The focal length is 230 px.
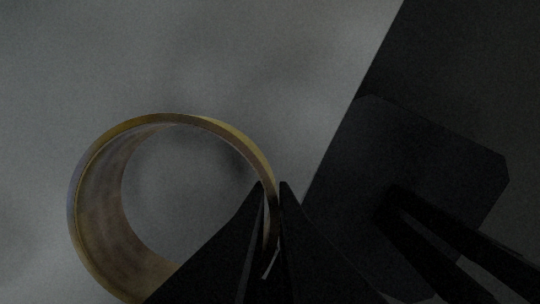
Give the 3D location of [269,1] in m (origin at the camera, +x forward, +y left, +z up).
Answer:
(0.150, 0.000, 0.098)

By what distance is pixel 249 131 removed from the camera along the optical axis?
0.536 ft

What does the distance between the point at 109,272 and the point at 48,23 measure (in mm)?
170

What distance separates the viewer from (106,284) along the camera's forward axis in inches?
3.86

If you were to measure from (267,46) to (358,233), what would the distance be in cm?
80.0

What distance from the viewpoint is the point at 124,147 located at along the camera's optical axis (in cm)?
10.7

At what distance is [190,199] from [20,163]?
0.425ft

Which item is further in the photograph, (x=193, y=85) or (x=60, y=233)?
(x=60, y=233)

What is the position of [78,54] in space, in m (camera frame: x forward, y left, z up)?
(0.159, 0.131, 0.067)

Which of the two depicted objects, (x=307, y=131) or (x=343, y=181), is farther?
(x=343, y=181)

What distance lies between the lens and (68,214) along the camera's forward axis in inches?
3.71

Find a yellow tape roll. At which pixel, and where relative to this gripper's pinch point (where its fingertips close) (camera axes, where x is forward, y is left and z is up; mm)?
[110, 262], offset (-6, 73, -31)

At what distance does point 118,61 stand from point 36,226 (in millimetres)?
146

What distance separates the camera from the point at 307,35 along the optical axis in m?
0.15

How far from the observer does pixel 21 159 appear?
0.17m

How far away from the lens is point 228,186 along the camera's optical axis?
0.17 meters

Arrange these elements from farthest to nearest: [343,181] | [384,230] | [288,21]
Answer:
[343,181], [384,230], [288,21]

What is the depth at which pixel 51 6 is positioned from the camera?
0.15m
